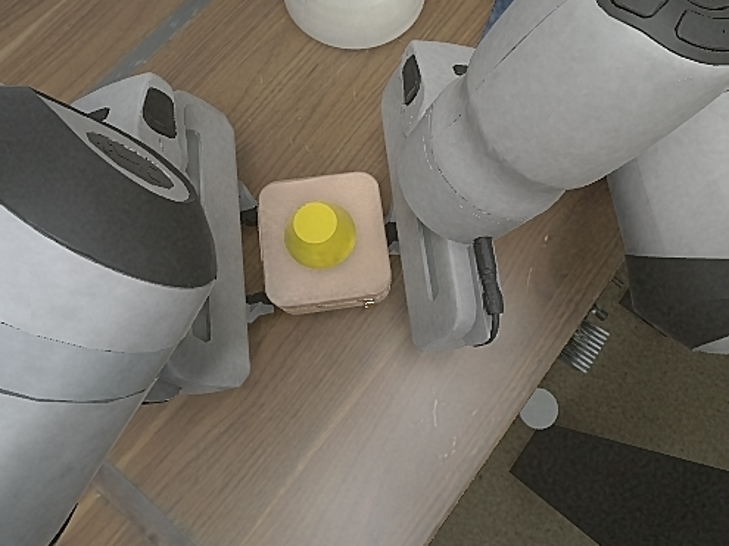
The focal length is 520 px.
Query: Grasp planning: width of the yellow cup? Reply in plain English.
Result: Best guess: 52 millimeters.
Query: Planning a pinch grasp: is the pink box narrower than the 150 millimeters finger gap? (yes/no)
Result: yes
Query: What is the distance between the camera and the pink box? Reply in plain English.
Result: Somewhere near 385 millimeters.
